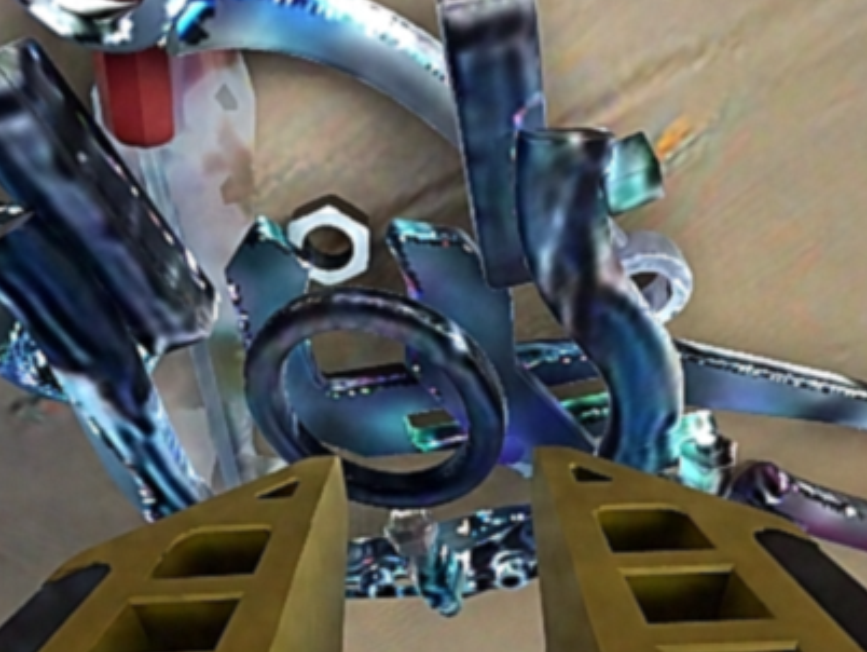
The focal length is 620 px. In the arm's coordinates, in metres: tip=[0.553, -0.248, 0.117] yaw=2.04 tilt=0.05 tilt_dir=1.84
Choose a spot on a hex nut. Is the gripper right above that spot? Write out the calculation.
Hex nut: pixel (331, 212)
Going straight down, the gripper lands at: (431, 380)
Error right in the picture: about -0.015 m
Error up in the picture: about 0.029 m
Picture right, in the arm's axes = (cos(yaw), sin(yaw)) = (cos(2.04), sin(2.04)) = (-0.452, 0.892)
Picture up, in the arm's axes = (-sin(yaw), cos(yaw)) = (-0.892, -0.452)
Move = error right * picture right + error up * picture up = -0.015 * (-0.452, 0.892) + 0.029 * (-0.892, -0.452) = (-0.019, -0.026) m
New position = tip + move = (0.553, -0.248) + (-0.019, -0.026) = (0.534, -0.274) m
Length of the move = sqrt((-0.019)^2 + (-0.026)^2) = 0.032 m
Lined up (within 0.02 m)? 0.032 >= 0.02, so no
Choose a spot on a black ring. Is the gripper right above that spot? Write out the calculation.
Black ring: pixel (285, 432)
Going straight down, the gripper lands at: (431, 380)
Error right in the picture: about -0.027 m
Error up in the picture: about -0.007 m
Picture right, in the arm's axes = (cos(yaw), sin(yaw)) = (cos(2.04), sin(2.04)) = (-0.452, 0.892)
Picture up, in the arm's axes = (-sin(yaw), cos(yaw)) = (-0.892, -0.452)
Move = error right * picture right + error up * picture up = -0.027 * (-0.452, 0.892) + (-0.007) * (-0.892, -0.452) = (0.018, -0.021) m
New position = tip + move = (0.553, -0.248) + (0.018, -0.021) = (0.571, -0.269) m
Length of the move = sqrt(0.018^2 + (-0.021)^2) = 0.028 m
Lined up (within 0.02 m)? 0.028 >= 0.02, so no
